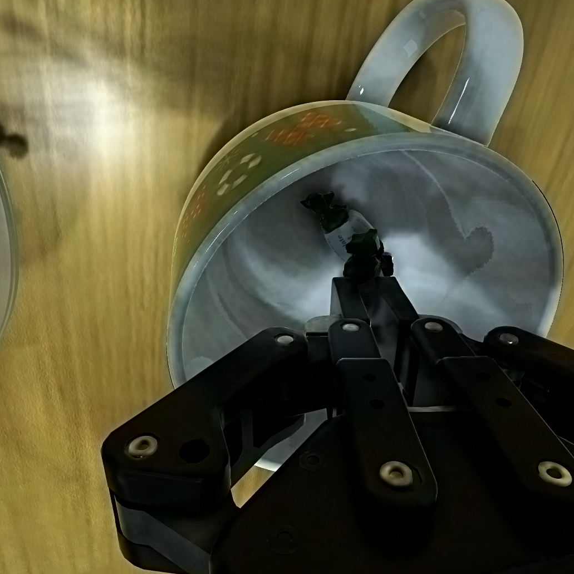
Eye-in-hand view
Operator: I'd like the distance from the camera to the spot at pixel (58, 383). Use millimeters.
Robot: 230
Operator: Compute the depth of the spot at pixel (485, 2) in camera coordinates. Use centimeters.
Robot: 11.8
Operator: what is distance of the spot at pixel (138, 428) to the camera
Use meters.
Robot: 0.089
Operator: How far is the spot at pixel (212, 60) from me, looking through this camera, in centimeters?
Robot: 17.3
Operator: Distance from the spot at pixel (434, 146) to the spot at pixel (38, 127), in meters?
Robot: 0.142
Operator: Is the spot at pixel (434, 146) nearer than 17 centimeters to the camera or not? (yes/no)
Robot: yes
